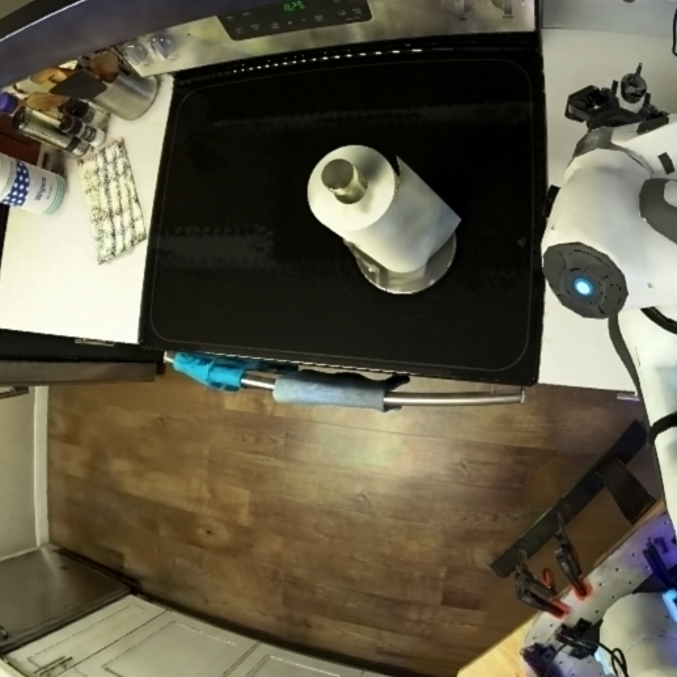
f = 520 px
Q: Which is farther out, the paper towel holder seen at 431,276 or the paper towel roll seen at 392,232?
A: the paper towel holder
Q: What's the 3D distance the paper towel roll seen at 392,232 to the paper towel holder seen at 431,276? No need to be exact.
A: 22 centimeters
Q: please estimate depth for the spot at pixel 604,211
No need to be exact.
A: 34 centimeters
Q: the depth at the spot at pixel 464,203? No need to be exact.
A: 80 centimeters
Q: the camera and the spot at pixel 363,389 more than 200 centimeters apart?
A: no
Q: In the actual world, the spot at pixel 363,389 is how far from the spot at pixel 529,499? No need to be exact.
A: 100 centimeters
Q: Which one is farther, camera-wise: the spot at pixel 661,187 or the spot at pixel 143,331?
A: the spot at pixel 143,331
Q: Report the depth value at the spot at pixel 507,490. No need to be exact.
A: 161 centimeters
